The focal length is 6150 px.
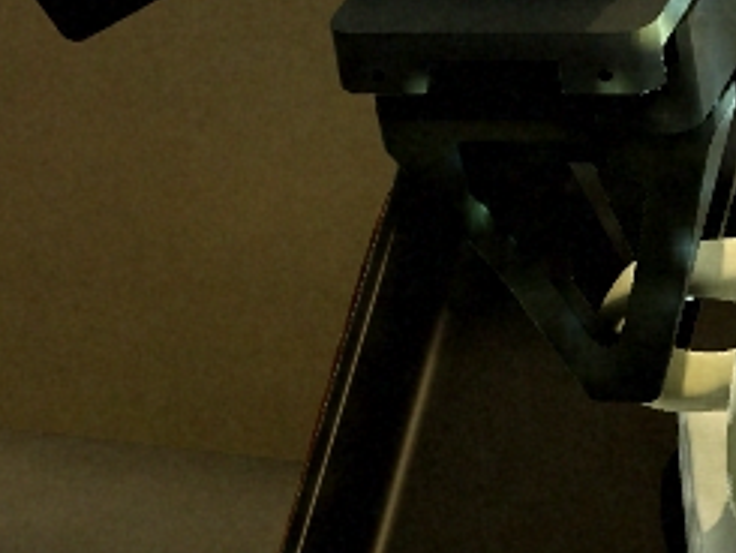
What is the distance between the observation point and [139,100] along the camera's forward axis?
8.287 ft

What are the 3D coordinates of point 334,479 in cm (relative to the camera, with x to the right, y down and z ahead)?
(-0.7, 4.1, 124.5)

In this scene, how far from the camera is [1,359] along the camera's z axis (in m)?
2.612

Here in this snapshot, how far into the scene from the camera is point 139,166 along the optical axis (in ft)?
8.340

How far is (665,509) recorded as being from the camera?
1254mm

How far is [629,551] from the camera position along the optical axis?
1240mm

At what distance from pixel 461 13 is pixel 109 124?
1.392m

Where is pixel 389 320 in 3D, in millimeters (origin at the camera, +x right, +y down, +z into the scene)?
(4, 9, 1303)

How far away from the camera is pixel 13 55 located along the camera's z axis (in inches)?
99.74

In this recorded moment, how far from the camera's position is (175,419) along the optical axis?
2.600 m

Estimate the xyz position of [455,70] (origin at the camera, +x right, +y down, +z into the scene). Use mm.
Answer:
(17, -39, 1172)

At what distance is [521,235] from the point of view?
3.933 feet

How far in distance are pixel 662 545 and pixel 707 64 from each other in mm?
125

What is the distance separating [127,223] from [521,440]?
4.219ft

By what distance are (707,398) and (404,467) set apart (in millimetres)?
85

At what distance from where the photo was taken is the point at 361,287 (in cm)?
130.9
